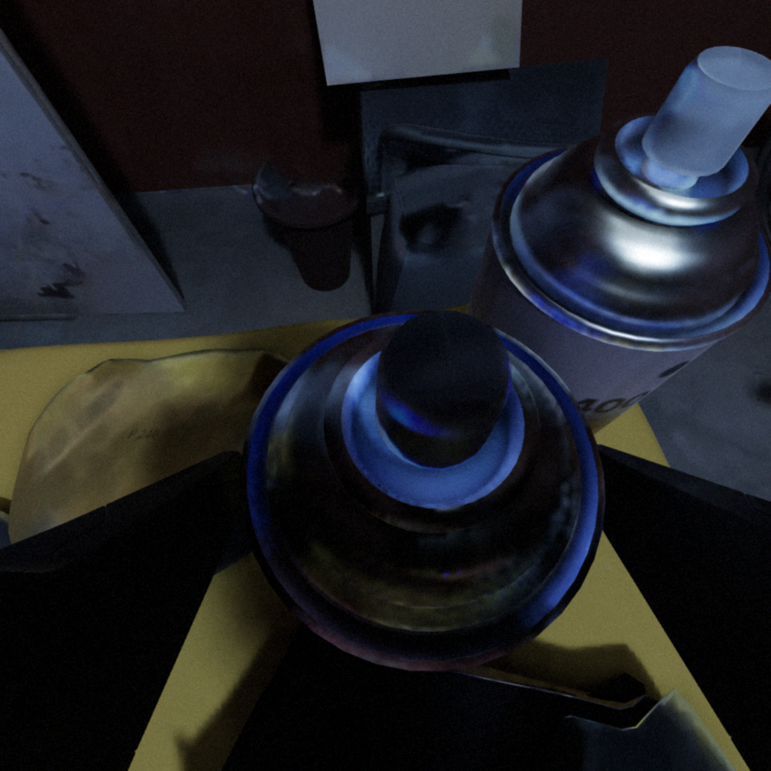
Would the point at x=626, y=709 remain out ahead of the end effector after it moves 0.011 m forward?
yes
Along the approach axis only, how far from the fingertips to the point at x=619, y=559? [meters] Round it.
0.08 m
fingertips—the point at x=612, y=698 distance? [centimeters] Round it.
18 cm
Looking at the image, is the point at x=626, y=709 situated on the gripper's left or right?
right
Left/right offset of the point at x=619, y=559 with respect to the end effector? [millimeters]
right: 115 mm
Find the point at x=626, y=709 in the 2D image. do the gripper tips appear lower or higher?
higher
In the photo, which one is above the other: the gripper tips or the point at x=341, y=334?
the point at x=341, y=334
